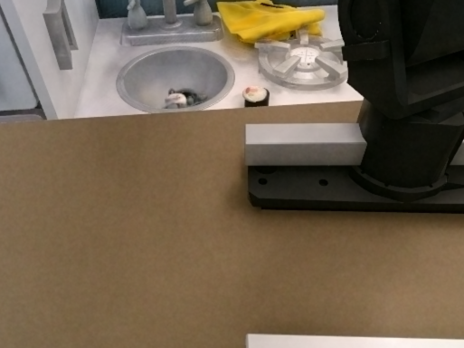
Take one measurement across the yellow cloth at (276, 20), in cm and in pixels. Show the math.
True size ≈ 14.2 cm
Edge pixels: (225, 23), (323, 19)
Size in the image = √((323 - 225)² + (23 - 19)²) = 98 px
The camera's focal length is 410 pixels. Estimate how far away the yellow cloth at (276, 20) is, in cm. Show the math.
Depth = focal length · true size / size in the image = 410 · 14.2 / 98 = 59.4 cm
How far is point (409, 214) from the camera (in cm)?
27.4
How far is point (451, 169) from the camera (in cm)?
26.6
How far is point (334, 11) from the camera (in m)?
0.682
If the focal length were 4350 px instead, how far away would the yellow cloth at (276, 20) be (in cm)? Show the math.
Depth = focal length · true size / size in the image = 4350 · 14.2 / 98 = 630.3 cm
